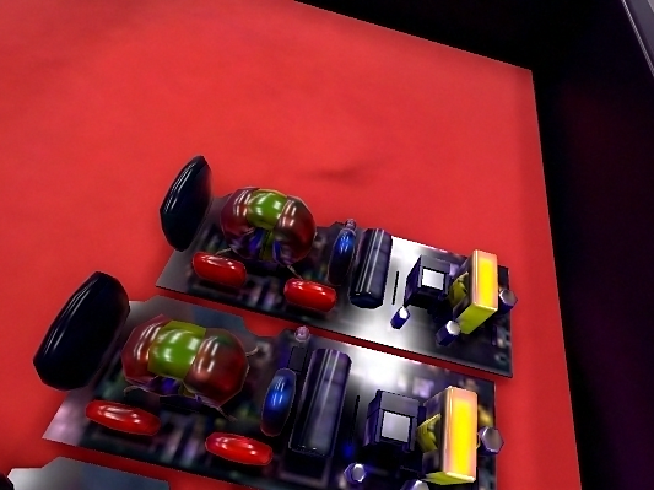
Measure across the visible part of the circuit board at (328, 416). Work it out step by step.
Physical size ≈ 16.7 cm
Endpoints: (39, 347), (495, 456)
Apparent size = √((495 - 39)² + (456 - 347)²) = 469 px
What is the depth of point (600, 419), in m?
0.18
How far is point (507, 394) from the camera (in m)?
0.18
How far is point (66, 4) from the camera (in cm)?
28.3
